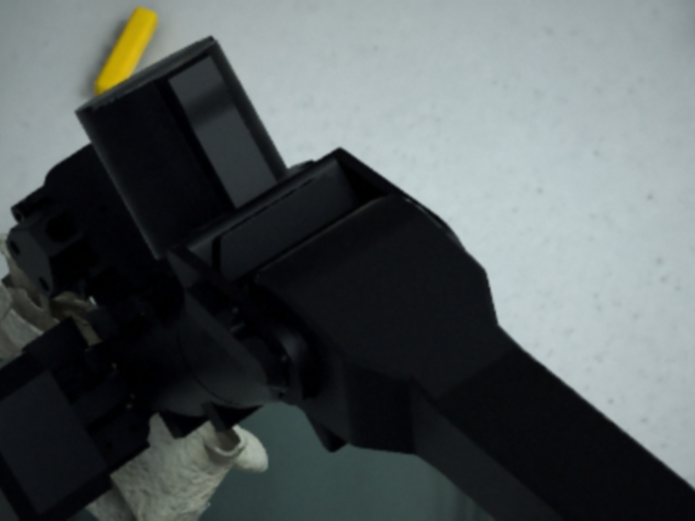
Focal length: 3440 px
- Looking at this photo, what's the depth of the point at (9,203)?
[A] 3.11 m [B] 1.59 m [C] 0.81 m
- [B]
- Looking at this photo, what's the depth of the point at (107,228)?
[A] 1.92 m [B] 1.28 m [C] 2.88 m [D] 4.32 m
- [B]
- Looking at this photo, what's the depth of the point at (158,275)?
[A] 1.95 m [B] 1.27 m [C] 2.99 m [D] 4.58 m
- [B]
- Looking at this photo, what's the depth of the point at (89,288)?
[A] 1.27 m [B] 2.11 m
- [A]
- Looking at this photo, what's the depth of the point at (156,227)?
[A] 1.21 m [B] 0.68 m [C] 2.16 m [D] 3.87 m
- [A]
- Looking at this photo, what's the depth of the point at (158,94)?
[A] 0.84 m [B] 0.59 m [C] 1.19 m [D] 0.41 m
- [C]
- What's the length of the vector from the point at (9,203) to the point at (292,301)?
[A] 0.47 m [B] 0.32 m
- [A]
